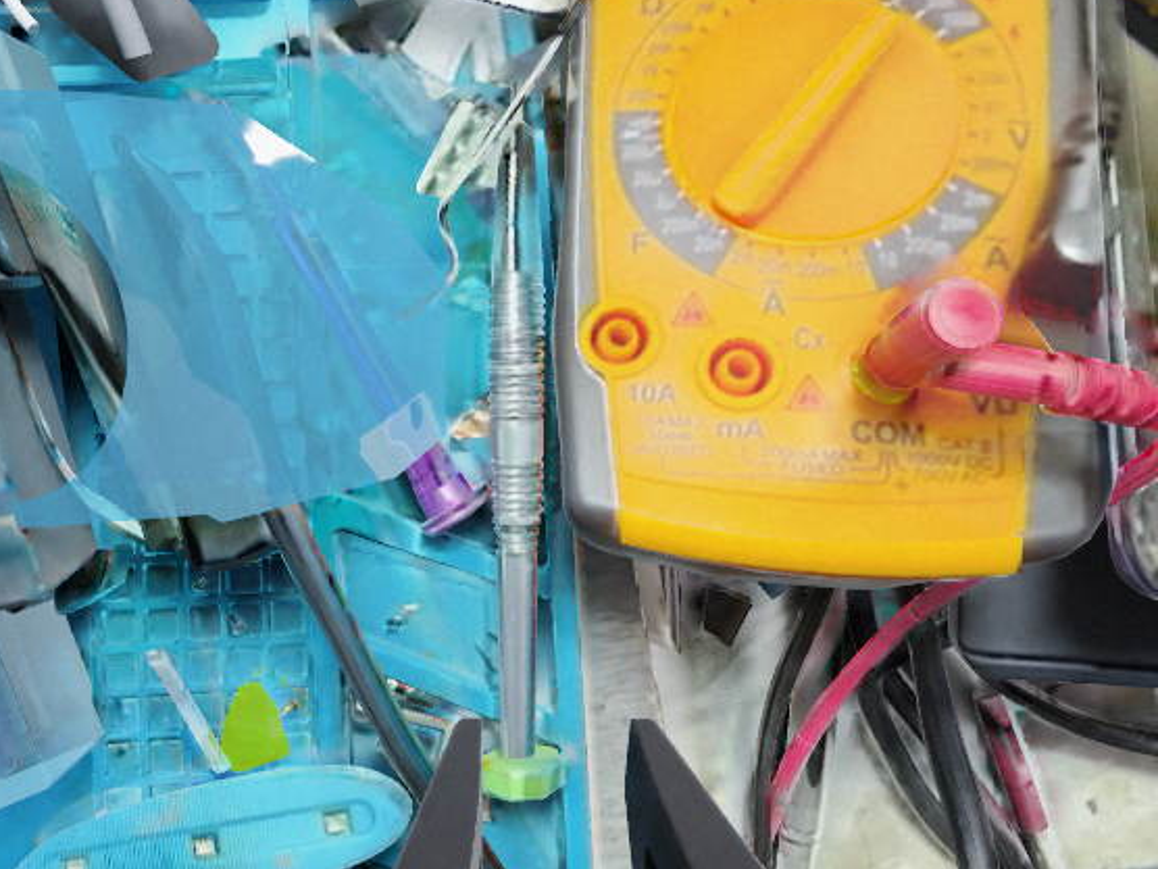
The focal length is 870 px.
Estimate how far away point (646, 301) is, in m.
0.139
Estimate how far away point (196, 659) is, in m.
0.170
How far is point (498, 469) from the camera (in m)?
0.160
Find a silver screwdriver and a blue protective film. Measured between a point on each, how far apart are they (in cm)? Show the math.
Silver screwdriver: pixel (511, 361), depth: about 15.9 cm
Blue protective film: pixel (236, 411), depth: about 13.7 cm
Offset across the image: about 4.5 cm
Depth offset = 15.9 - 13.7 = 2.2 cm
Total distance = sqrt(offset across the image^2 + depth offset^2) = sqrt(4.5^2 + 2.2^2) = 5.0 cm
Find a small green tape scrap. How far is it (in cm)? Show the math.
Pixel: (261, 722)
Edges: (237, 690), (262, 764)
Span in the image = sqrt((262 - 237)^2 + (764 - 690)^2) = 78 px
Physical span: about 1.4 cm
Depth = focal length * physical span / span in the image = 870 * 1.4 / 78 = 15.6 cm
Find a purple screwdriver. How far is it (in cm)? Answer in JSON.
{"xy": [446, 478], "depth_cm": 16.0}
